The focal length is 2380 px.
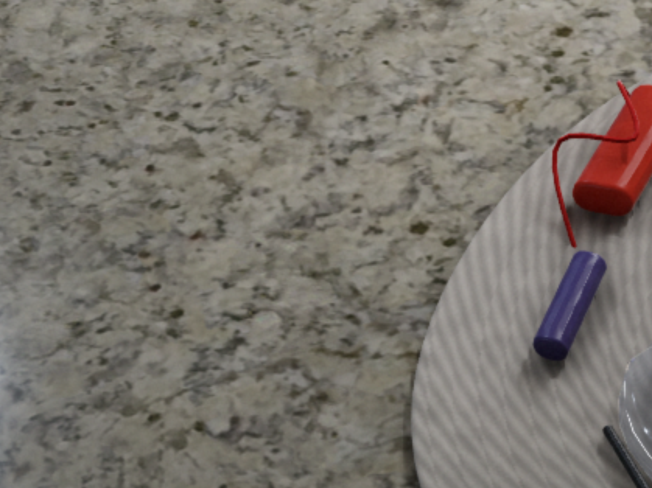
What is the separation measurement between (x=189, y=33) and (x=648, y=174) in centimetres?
22.8

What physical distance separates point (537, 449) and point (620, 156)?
144mm

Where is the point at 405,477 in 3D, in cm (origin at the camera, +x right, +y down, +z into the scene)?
(2.9, 8.4, 85.8)

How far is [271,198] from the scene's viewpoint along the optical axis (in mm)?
971

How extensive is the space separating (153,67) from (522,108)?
0.164 meters

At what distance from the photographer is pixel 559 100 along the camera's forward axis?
100.0 cm

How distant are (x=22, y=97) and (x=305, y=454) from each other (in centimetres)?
24.8

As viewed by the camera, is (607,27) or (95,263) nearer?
(95,263)

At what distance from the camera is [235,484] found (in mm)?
862

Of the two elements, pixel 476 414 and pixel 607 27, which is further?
pixel 607 27

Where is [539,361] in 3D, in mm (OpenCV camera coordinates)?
(79, 44, 887)

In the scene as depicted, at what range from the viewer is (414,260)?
3.078ft

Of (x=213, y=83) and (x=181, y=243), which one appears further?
(x=213, y=83)

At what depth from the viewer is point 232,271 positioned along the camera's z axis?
37.09 inches

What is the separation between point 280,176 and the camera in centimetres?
98.0

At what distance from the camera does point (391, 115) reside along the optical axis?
100.2 centimetres

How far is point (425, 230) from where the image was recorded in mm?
950

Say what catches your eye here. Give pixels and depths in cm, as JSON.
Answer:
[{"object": "thin black stick", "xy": [629, 465], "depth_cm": 84.1}]
